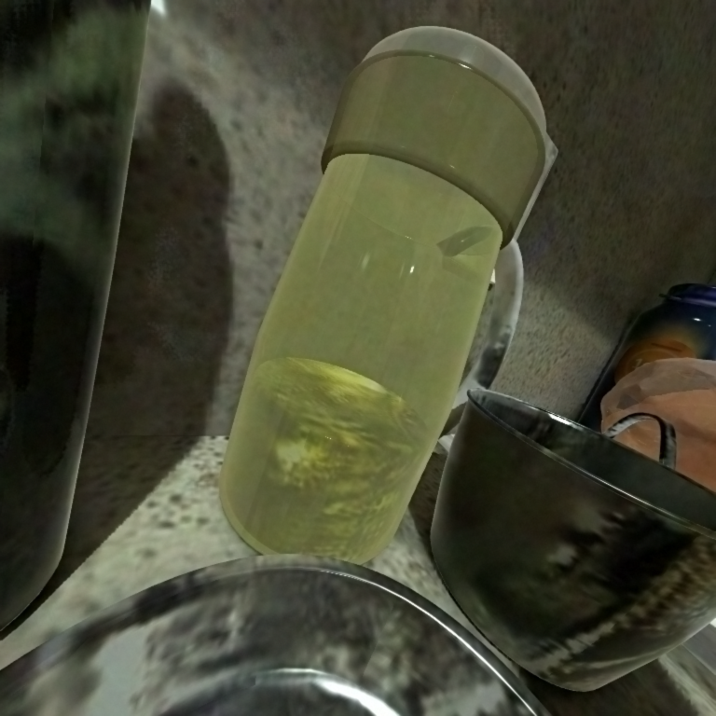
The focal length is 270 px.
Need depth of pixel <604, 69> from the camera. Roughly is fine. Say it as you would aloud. Twenty-one centimetres.
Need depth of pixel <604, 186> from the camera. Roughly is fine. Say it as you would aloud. Twenty-seven centimetres.
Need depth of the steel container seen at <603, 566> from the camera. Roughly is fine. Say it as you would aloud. Eight centimetres.
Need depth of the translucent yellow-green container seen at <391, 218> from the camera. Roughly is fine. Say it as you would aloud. Eight centimetres.
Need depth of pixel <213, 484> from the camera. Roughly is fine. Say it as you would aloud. Thirteen centimetres.
